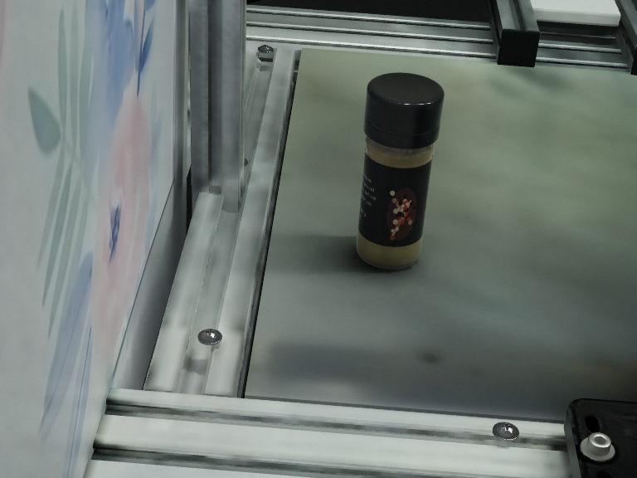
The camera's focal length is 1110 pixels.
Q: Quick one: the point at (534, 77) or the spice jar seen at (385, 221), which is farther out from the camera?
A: the point at (534, 77)
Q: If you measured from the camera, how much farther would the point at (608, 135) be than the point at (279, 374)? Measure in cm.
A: Roughly 24.2 centimeters.
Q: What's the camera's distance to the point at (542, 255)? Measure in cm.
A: The camera is 65.7 centimeters from the point at (542, 255).
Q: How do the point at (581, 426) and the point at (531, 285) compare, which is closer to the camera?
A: The point at (581, 426) is closer to the camera.
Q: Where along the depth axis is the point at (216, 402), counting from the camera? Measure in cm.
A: Depth: 53.3 centimeters.
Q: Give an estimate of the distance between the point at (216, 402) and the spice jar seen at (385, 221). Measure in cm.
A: 14.8 centimeters
